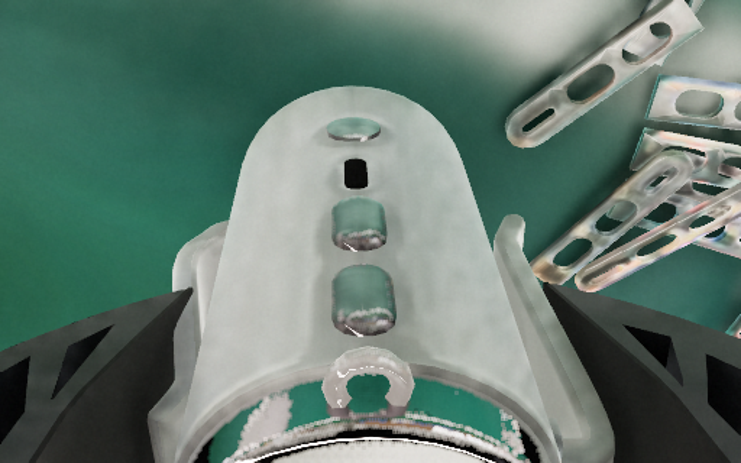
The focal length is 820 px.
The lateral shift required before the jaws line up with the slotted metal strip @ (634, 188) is 62mm to the right.
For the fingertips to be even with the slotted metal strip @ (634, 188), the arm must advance 66mm.
